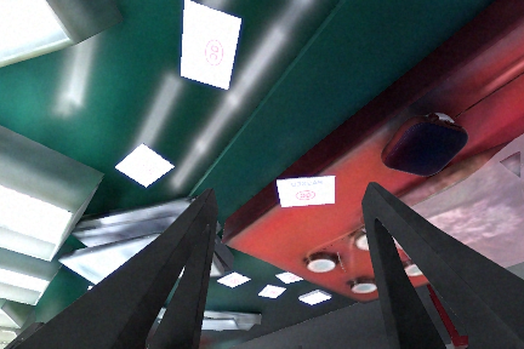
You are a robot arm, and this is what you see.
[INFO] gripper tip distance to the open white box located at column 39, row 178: 22 centimetres
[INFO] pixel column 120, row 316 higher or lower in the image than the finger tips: lower
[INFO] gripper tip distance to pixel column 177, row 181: 17 centimetres
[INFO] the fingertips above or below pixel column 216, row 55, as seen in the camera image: below
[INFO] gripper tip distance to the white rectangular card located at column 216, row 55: 11 centimetres
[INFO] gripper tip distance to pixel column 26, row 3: 16 centimetres
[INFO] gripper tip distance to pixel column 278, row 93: 10 centimetres
